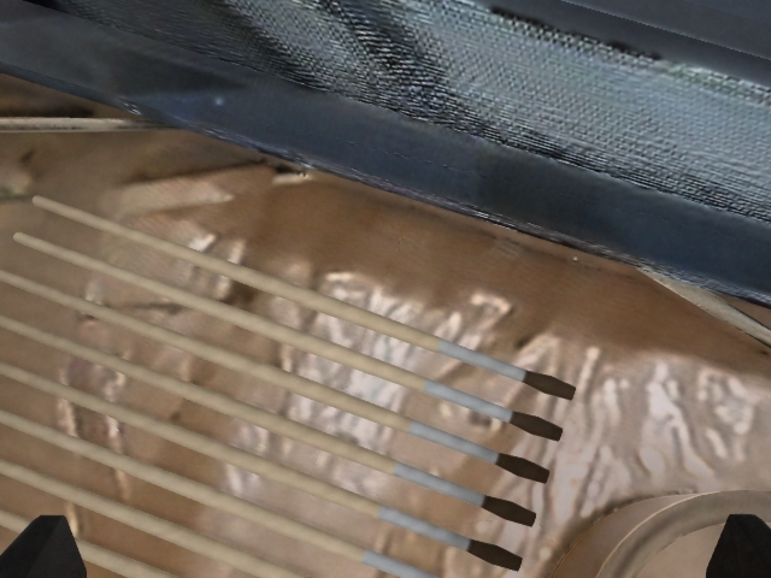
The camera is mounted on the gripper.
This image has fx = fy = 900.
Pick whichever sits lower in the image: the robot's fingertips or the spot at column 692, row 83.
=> The robot's fingertips
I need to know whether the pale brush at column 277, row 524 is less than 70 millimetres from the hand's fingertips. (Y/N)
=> N
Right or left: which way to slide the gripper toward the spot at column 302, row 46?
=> Left
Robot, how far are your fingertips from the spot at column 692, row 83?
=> 149 millimetres
